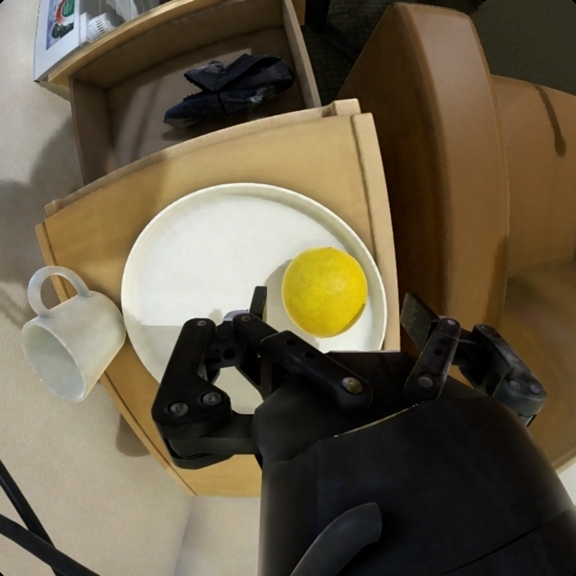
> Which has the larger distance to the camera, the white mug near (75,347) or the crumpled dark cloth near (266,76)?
the crumpled dark cloth
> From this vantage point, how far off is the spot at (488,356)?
11.1 centimeters
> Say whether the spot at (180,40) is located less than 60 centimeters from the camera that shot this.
yes
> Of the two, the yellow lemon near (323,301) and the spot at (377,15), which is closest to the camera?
the yellow lemon near (323,301)
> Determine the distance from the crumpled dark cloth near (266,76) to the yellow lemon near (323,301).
28.3 centimeters
